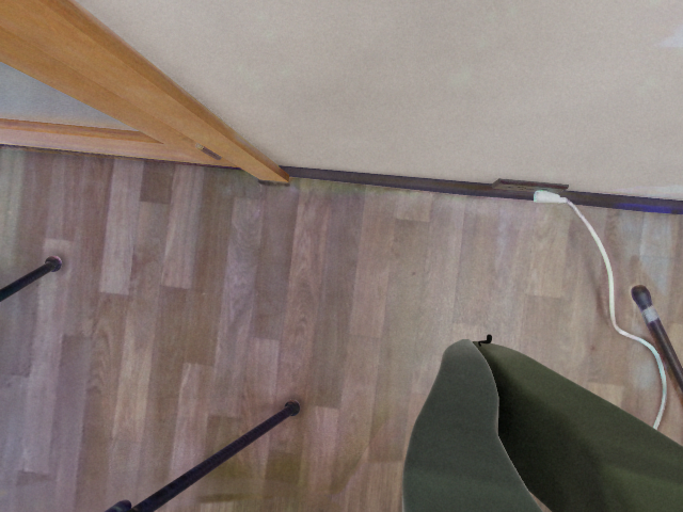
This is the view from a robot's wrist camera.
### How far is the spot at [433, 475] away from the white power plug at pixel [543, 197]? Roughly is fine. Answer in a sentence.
The direct distance between the spot at [433, 475] and the white power plug at pixel [543, 197] works out to 93cm.

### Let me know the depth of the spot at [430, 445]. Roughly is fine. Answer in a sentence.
The z-distance from the camera to the spot at [430, 445] is 10cm.

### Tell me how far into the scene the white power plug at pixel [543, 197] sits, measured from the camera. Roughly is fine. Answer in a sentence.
The z-distance from the camera to the white power plug at pixel [543, 197] is 95cm.

